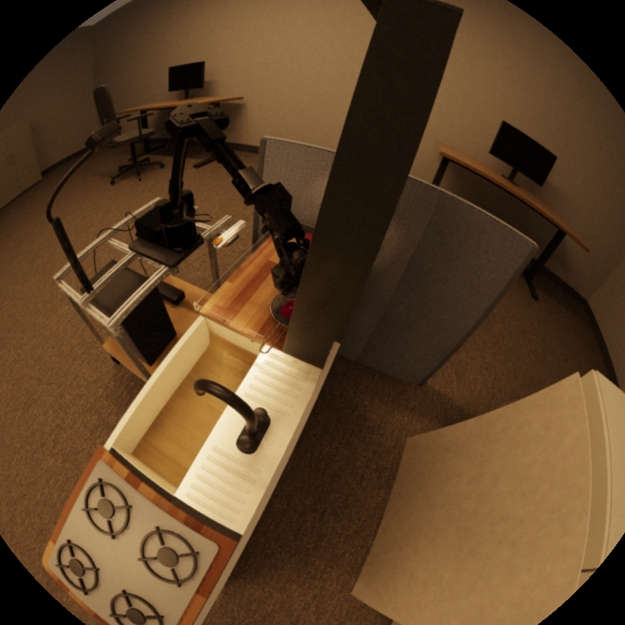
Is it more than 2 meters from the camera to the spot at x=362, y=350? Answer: No
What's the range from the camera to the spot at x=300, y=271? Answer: Roughly 0.388 meters
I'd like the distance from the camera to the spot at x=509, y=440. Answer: Roughly 0.472 meters
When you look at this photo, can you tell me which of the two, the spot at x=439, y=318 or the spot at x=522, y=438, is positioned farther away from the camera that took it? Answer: The spot at x=439, y=318
